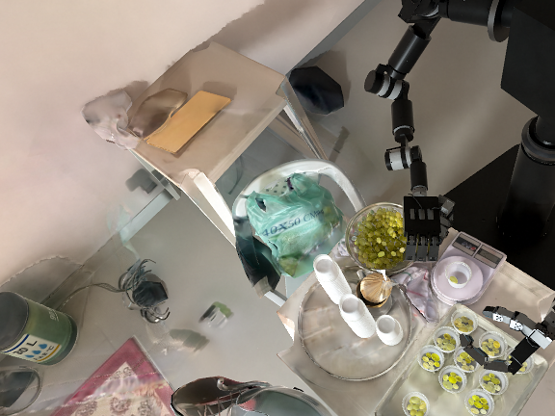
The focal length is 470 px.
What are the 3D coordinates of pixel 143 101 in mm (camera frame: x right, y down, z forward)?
(-643, -510, 2259)

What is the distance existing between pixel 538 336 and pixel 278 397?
736mm

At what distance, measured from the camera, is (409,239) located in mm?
1321

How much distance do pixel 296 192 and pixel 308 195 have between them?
0.178 feet

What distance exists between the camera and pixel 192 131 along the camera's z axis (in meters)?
2.14

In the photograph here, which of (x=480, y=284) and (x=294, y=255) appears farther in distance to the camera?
(x=294, y=255)

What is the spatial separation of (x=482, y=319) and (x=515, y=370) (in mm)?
265

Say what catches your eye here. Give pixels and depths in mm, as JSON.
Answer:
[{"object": "green plastic bag", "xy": [279, 228], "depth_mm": 1837}, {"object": "white plastic chair", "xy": [280, 175], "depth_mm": 1921}, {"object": "yellow-tan board", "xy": [190, 117], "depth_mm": 2185}]

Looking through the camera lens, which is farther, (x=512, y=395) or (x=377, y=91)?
(x=377, y=91)

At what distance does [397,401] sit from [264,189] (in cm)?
93.8

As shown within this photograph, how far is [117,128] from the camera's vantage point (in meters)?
2.24

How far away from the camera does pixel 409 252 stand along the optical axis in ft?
4.41

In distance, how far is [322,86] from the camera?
2884 mm

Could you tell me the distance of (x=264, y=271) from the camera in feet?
6.22

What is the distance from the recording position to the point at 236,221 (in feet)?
6.38

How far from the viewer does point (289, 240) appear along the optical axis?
6.114 feet

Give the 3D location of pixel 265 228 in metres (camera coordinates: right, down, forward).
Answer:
(-0.047, 0.081, 1.844)

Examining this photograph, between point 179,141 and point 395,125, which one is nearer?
point 395,125
